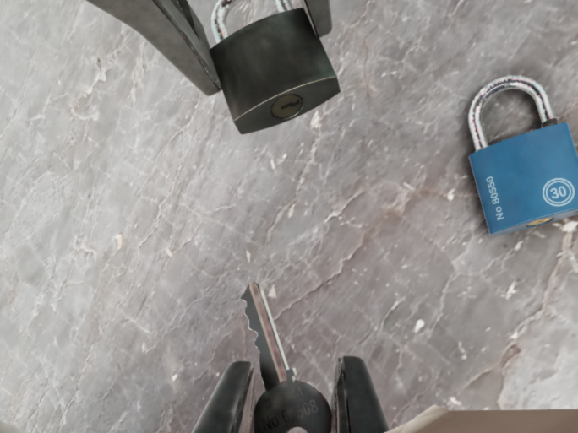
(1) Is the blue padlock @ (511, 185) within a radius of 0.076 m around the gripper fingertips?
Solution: Nope.
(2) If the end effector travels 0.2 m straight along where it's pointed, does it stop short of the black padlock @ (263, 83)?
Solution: Nope.
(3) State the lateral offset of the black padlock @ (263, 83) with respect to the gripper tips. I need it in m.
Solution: Left: 0.009 m.
